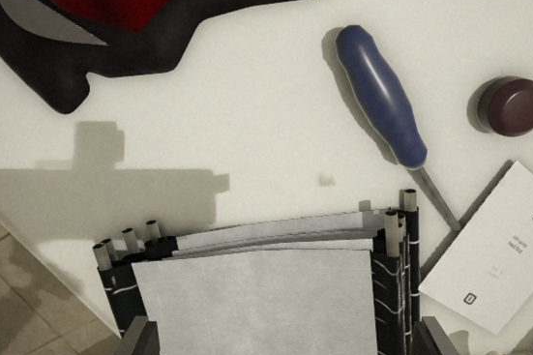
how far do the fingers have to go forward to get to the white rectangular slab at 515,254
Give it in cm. 19.8
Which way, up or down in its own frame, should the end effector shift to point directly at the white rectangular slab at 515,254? down
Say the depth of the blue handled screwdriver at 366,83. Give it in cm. 27.0
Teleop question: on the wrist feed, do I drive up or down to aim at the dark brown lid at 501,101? up
